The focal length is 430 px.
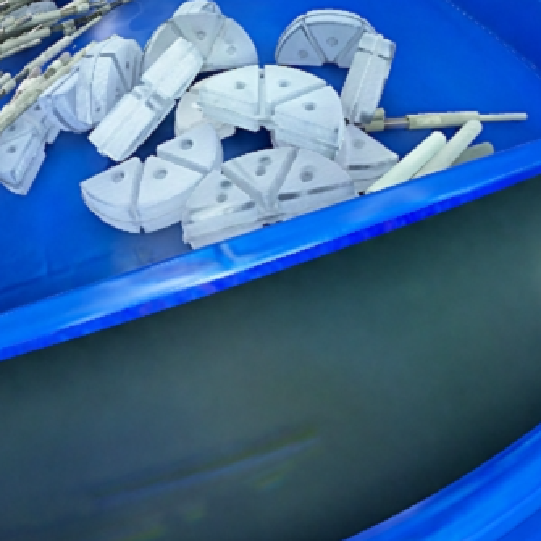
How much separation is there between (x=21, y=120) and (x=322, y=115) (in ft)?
0.320

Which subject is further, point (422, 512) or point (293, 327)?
point (293, 327)

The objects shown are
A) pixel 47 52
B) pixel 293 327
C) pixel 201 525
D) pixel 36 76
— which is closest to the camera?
pixel 201 525

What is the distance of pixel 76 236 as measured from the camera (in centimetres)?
10.7

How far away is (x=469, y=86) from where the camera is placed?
0.136 m

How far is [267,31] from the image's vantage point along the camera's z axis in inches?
6.19

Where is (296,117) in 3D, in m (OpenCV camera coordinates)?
(0.006, -0.036, 0.097)

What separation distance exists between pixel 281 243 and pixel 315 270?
0.033 m

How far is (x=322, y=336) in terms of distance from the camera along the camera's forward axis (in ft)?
0.309

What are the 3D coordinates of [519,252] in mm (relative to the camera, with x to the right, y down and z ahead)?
(67, -3, 102)

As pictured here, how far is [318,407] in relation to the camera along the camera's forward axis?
0.086 m

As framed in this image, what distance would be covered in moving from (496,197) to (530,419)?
0.064 metres

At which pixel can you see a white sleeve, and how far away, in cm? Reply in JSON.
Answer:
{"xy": [430, 167], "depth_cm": 10.2}

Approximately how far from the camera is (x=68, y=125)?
114mm

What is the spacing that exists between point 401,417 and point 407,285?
3.2 centimetres

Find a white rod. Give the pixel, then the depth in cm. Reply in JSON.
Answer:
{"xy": [33, 23], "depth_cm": 15.2}

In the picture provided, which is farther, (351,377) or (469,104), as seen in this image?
(469,104)

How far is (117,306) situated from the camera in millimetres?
66

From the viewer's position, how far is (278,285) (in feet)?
0.332
